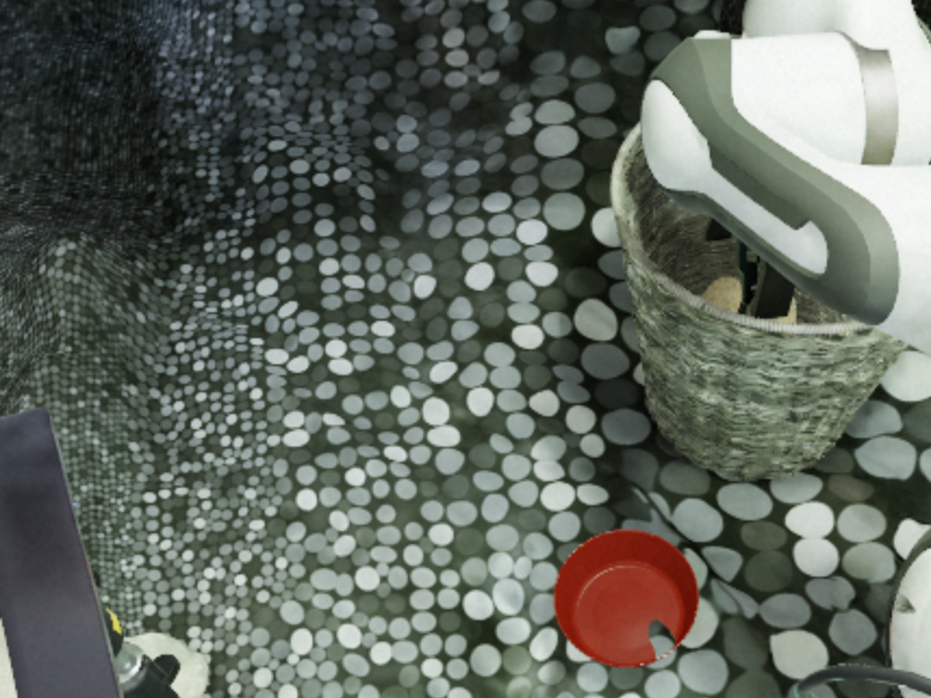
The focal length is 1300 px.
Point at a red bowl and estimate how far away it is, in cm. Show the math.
Position in the image: (604, 592)
Edges: (576, 647), (675, 548)
Size in the image = sqrt((675 - 576)**2 + (647 - 548)**2) = 140 px
Actual size ~ 11.7 cm
Distance = focal length * actual size / size in the image = 1300 * 11.7 / 140 = 108.6 cm
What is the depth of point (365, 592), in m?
1.151
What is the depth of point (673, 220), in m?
1.144
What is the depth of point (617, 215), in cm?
98.2
